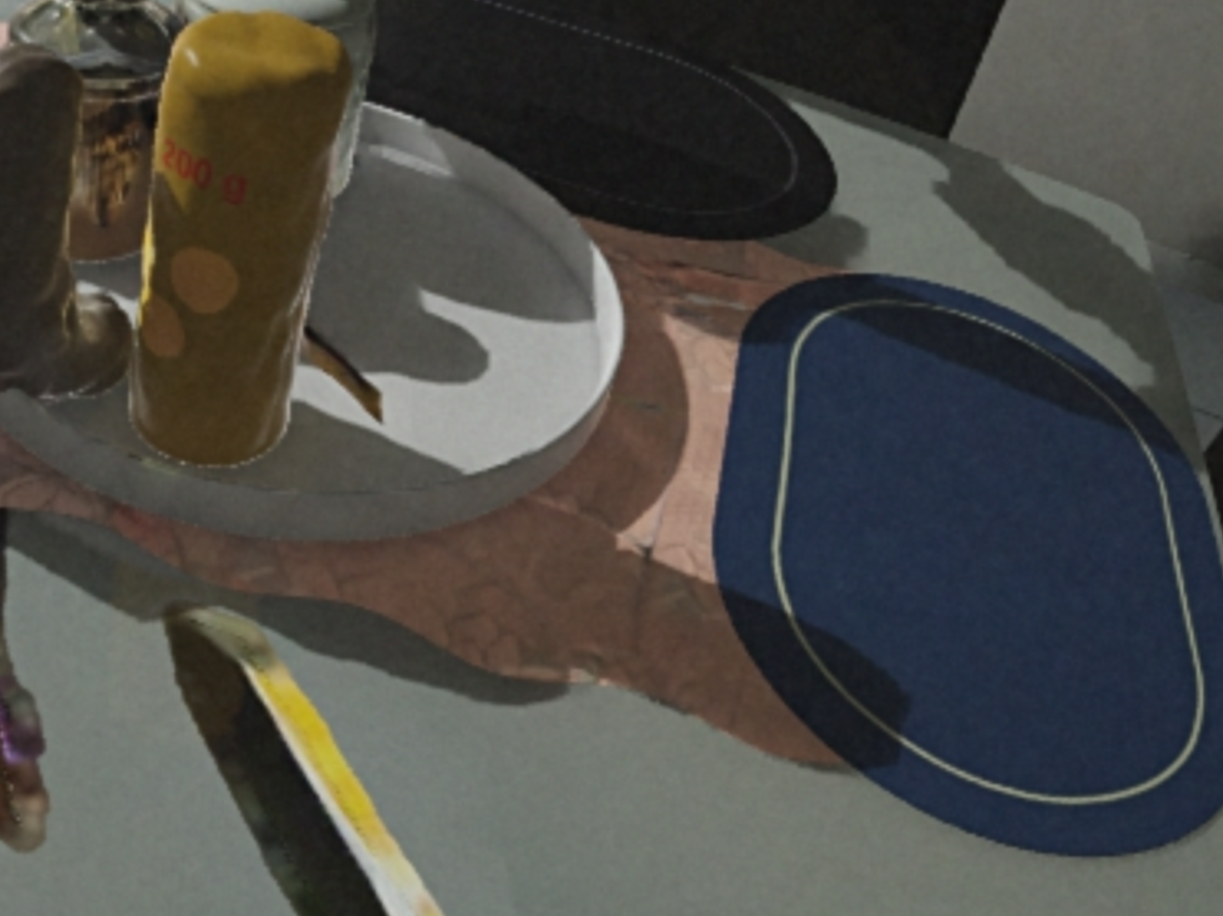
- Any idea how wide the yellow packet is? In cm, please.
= 7.2
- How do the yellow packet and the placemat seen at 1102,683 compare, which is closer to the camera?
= yellow packet
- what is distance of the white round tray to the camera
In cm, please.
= 79.2
